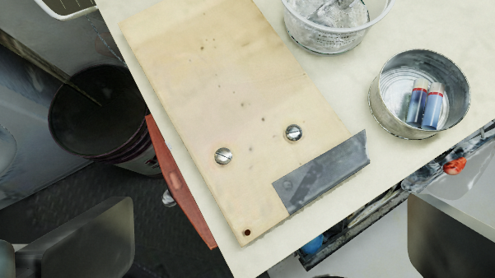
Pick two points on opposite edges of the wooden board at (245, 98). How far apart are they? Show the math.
Physical size ≈ 13.7 cm
Edge pixels: (179, 135), (302, 67)
Size in the image = √((302 - 179)² + (135 - 67)²) = 141 px
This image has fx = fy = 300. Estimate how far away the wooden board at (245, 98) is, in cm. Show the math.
Distance from the camera = focal length × physical size / size in the image = 300 × 13.7 / 141 = 29.1 cm
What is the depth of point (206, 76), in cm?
30.0
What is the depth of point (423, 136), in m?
0.291
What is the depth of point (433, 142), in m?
0.301
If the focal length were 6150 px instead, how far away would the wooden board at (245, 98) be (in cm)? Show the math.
Distance from the camera = focal length × physical size / size in the image = 6150 × 13.7 / 141 = 597.6 cm
